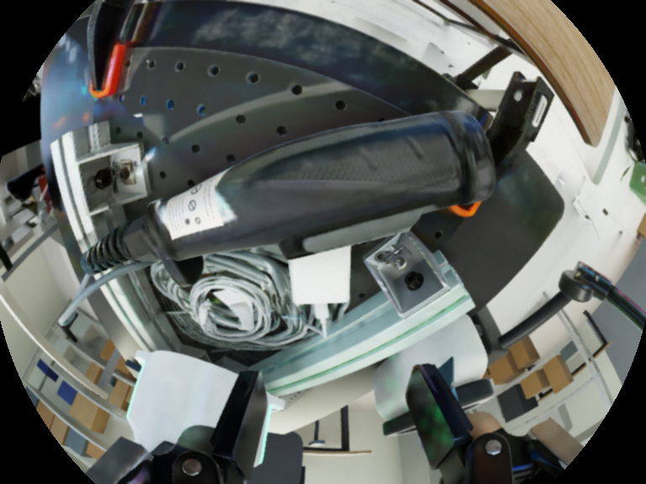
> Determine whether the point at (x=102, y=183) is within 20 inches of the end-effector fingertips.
Yes
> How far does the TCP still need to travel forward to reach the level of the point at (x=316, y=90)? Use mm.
52 millimetres
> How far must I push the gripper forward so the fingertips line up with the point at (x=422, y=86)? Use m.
0.059 metres
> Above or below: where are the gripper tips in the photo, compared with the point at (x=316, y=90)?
Below
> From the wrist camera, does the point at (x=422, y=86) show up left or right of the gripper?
Right
